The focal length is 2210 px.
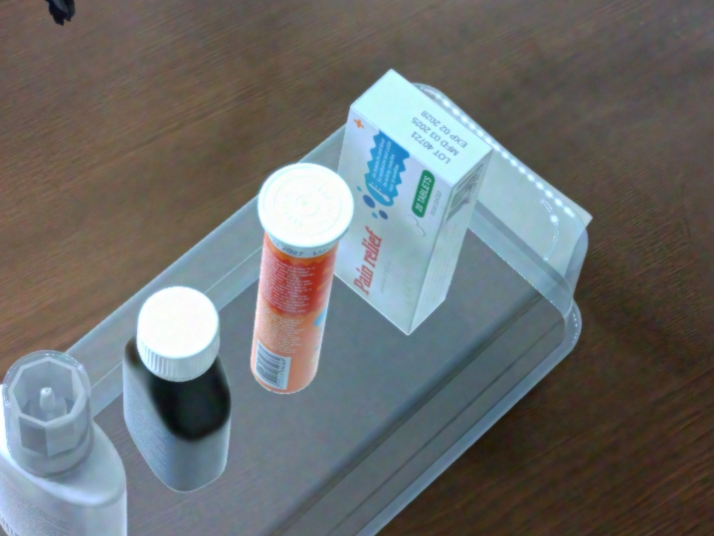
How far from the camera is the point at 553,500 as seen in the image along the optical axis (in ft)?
3.296

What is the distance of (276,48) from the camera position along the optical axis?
1.102 meters

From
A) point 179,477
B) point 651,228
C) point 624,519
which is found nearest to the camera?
point 179,477

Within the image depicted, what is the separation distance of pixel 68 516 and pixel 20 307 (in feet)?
0.816

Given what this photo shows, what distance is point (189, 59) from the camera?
43.10 inches

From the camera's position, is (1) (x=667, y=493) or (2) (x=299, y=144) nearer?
(1) (x=667, y=493)

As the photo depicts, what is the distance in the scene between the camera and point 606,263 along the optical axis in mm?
1063

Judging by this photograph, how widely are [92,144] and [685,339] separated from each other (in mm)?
299

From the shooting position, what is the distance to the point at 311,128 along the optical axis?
1.083 m

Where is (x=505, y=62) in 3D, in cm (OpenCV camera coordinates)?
(7.5, -10.3, 111.0)

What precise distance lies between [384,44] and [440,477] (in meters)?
0.233

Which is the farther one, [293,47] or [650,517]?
[293,47]

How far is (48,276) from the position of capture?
103.4 centimetres

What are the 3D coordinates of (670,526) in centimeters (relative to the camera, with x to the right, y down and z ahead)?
(14.3, 11.7, 100.4)

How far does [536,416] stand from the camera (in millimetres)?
1023

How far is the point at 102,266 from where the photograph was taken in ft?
3.408

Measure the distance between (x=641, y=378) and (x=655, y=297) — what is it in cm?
4.4
